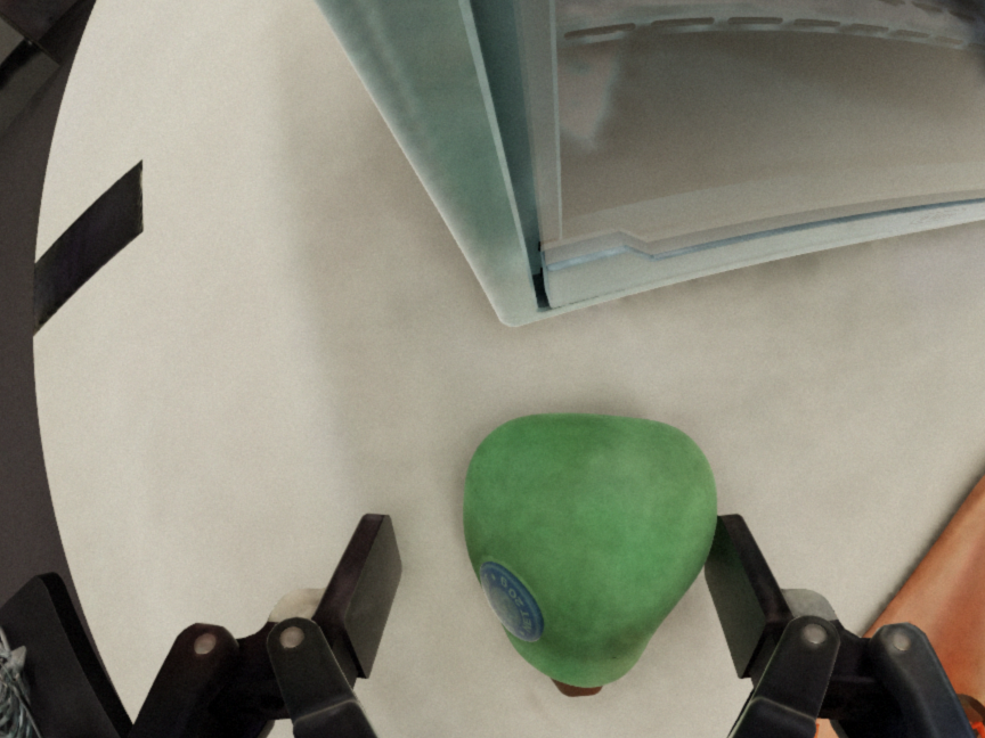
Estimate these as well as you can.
> Please report the left/right offset of the point at column 981, row 370 from the gripper. Answer in centimetres. Just the number. Positive means right.
19.0
> Sideways distance, fingertips to the point at column 136, row 121? Answer in centimetres. Just the number. Count right as positive.
-23.5
> How far does the point at column 773, row 412 sit from the gripper fingertips? Answer in centimetres. Just the number.
8.5
> Please estimate how far the point at column 981, row 370 lies ahead of the gripper tips along its pointing axis. Answer in centimetres. Just the number.
4.0
> Along the approach direction, how far must the gripper still advance to reach the point at column 136, row 121? Answer in centimetres. Just the number.
11.9
